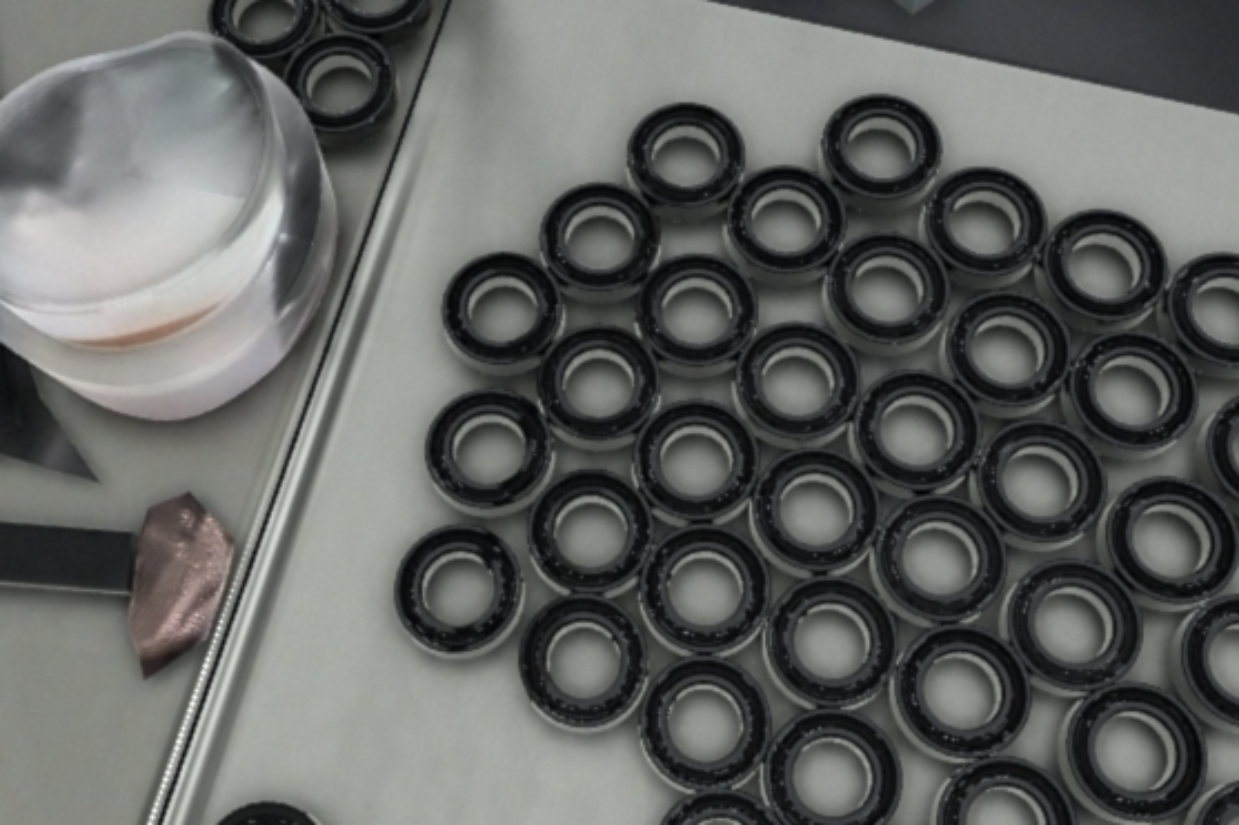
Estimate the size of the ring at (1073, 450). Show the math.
True span: about 7.2 cm
Opposite edges: (996, 433), (1083, 532)
Apparent span = sqrt((1083 - 996)^2 + (532 - 433)^2) = 132 px
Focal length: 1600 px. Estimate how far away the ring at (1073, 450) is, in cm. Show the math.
Depth = focal length * true span / apparent span = 1600 * 7.2 / 132 = 87.3 cm
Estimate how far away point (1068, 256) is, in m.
0.943
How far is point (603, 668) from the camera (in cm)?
89.2
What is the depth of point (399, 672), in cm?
89.6
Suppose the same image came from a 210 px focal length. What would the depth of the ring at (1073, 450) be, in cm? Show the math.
Depth = focal length * true span / apparent span = 210 * 7.2 / 132 = 11.5 cm
